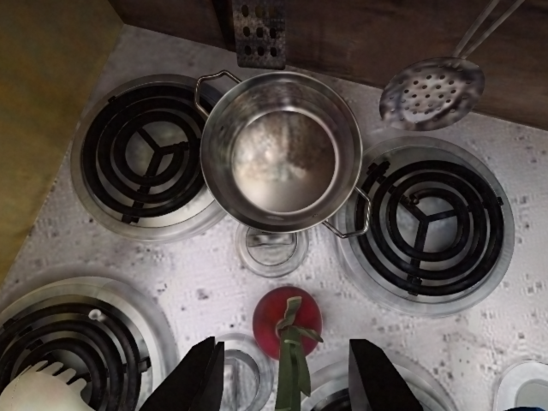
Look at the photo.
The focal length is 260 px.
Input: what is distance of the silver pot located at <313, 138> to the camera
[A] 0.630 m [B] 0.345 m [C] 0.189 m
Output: C
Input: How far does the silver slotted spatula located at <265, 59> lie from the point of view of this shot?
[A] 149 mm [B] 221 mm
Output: A
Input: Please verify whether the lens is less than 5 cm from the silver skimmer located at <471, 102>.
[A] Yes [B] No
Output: B
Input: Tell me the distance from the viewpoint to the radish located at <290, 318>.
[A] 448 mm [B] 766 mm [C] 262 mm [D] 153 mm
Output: D
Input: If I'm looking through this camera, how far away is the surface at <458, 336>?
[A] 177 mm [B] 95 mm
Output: A
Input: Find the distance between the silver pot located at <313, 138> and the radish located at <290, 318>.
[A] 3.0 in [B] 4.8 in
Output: B
